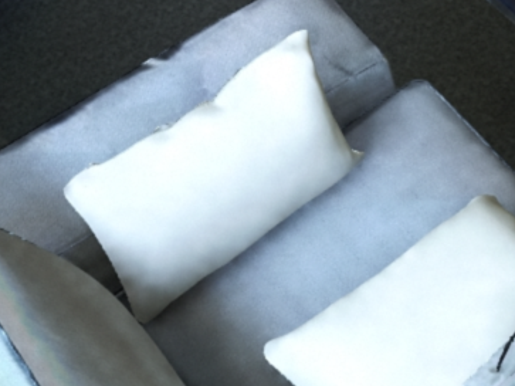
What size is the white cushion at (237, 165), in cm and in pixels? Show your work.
Physical size ≈ 39.3 cm
Edge pixels: (105, 251), (328, 107)
Size in the image = √((328 - 105)² + (251 - 107)²) = 265 px
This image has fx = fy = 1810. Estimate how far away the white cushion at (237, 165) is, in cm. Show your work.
Distance from the camera = focal length × physical size / size in the image = 1810 × 39.3 / 265 = 268.4 cm
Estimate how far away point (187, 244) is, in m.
2.673
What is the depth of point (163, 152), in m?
2.634
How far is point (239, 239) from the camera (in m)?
2.726
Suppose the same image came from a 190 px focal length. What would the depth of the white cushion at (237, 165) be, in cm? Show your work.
Distance from the camera = focal length × physical size / size in the image = 190 × 39.3 / 265 = 28.2 cm
